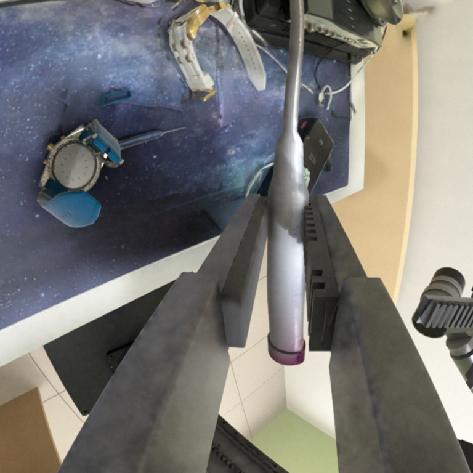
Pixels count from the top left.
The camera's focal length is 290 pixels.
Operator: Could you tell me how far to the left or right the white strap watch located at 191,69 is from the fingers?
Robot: Roughly 0.099 m to the left.
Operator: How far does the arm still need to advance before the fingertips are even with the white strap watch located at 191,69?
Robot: Close to 0.197 m.
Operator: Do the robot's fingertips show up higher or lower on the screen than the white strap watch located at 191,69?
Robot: In the picture, the robot's fingertips appear lower than the white strap watch located at 191,69.
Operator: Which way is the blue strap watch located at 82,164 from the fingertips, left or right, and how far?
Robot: 0.177 m to the left or so.
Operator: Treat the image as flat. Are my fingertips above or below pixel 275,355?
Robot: In the image, the fingertips are above pixel 275,355.
